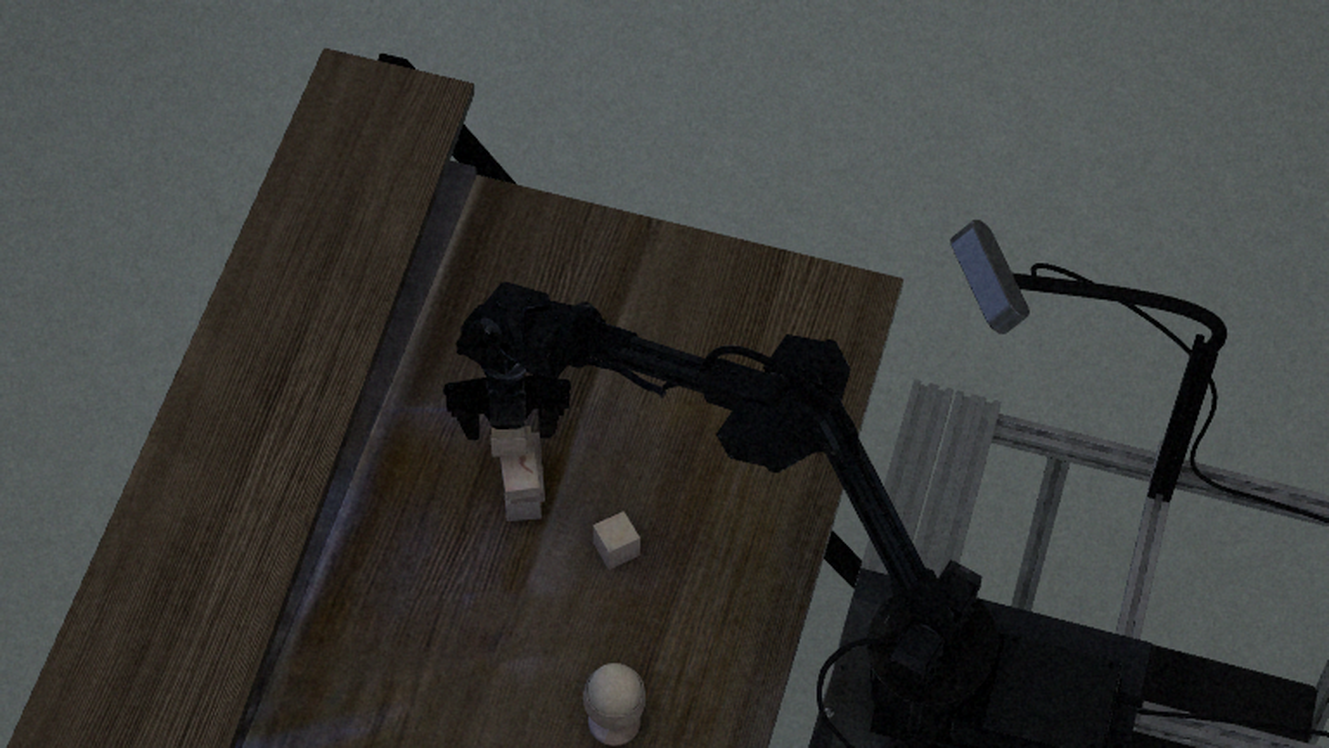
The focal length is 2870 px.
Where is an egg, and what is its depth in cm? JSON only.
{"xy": [616, 689], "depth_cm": 225.8}
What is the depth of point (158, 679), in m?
2.193
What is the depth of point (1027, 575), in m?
2.712
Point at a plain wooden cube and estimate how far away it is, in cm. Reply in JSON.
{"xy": [611, 548], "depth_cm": 238.1}
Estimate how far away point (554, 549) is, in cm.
241.4
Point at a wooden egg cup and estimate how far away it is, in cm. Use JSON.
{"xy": [622, 726], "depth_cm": 227.9}
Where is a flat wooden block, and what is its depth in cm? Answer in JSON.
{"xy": [518, 478], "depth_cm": 238.0}
